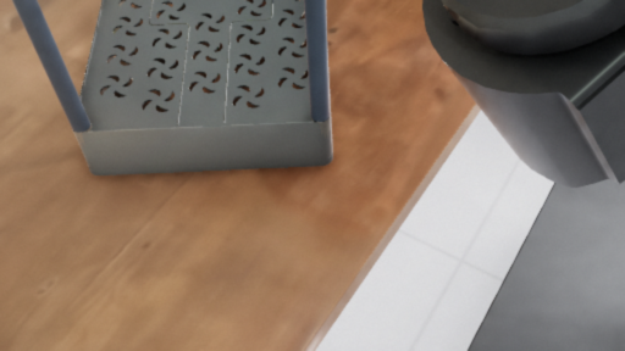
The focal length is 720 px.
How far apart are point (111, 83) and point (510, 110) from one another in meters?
0.48

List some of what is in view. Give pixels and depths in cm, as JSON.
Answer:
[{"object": "dark perforated tray", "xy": [280, 139], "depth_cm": 62.4}, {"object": "leg", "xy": [321, 90], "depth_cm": 57.8}]

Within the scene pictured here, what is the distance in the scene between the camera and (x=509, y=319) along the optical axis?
1.18 metres

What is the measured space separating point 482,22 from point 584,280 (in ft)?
3.60

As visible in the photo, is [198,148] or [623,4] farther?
[198,148]

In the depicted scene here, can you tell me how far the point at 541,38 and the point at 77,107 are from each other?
1.492 feet

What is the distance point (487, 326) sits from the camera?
117.8cm

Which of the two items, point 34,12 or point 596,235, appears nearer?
point 34,12

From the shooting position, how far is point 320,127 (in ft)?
2.01

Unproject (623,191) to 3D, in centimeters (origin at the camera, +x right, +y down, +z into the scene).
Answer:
(57.2, 3.0, 132.5)

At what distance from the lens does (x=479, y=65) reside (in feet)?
0.80

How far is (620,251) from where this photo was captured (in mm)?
1251

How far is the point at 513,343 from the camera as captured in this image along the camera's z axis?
1.16m

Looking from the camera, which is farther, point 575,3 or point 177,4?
point 177,4

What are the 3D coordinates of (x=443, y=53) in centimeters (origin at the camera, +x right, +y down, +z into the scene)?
(4.6, -4.3, 25.4)

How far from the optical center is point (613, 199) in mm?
1316

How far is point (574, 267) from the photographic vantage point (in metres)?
1.24

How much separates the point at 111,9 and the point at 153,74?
107 millimetres
